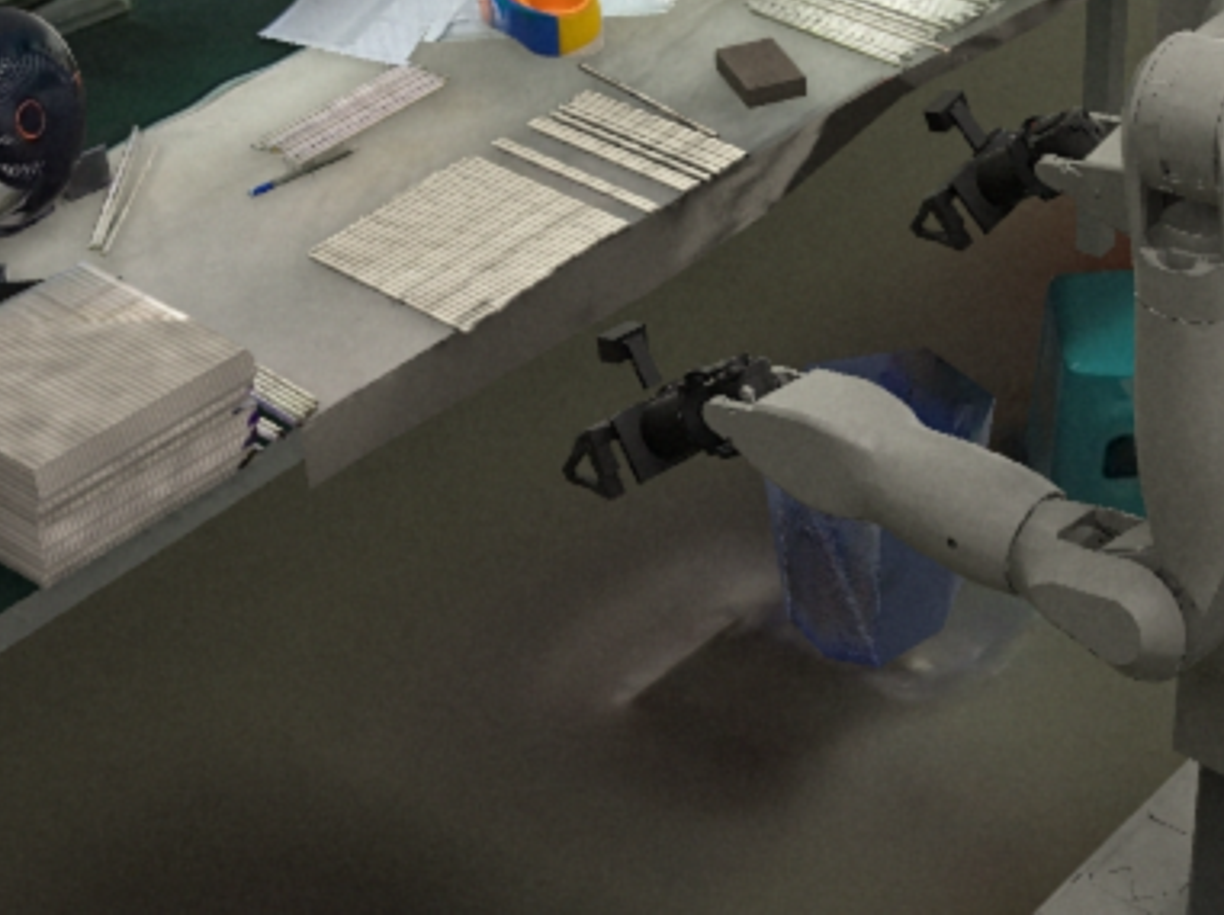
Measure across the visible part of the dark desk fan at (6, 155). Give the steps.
Actual size ≈ 23.8 cm
Endpoints: (6, 7), (6, 237)
Apparent size = 237 − 7 = 230 px
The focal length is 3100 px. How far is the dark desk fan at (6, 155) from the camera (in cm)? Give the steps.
Distance from the camera = focal length × actual size / apparent size = 3100 × 23.8 / 230 = 320.8 cm
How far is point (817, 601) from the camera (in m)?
3.659
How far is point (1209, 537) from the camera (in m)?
2.386
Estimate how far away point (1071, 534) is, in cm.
251.9
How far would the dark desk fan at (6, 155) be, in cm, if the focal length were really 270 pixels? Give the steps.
Distance from the camera = focal length × actual size / apparent size = 270 × 23.8 / 230 = 27.9 cm
